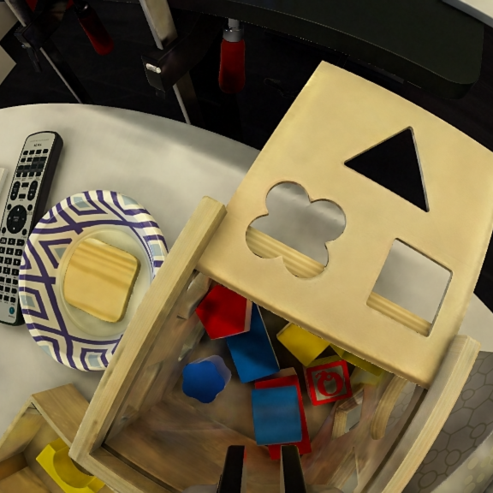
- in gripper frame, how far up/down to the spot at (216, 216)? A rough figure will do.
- The TCP, moving up or down in gripper coordinates to center on the spot at (216, 216), needs to go 10 centimeters up.
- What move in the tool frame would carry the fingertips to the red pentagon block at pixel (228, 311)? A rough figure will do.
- The hand-frame displacement from the fingertips to the red pentagon block at pixel (228, 311) is 2 centimeters left, 6 centimeters up and 6 centimeters forward.
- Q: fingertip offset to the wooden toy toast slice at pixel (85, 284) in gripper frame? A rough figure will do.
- It needs 16 centimeters left, 7 centimeters up and 14 centimeters forward.
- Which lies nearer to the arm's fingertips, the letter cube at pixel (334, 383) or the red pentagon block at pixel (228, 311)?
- Go with the red pentagon block.
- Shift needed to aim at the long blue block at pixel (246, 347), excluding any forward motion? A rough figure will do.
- Shift it 1 centimeter left and 3 centimeters up.
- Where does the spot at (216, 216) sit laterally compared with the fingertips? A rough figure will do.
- About 2 centimeters left, I think.
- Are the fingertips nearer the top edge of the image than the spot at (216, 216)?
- No.
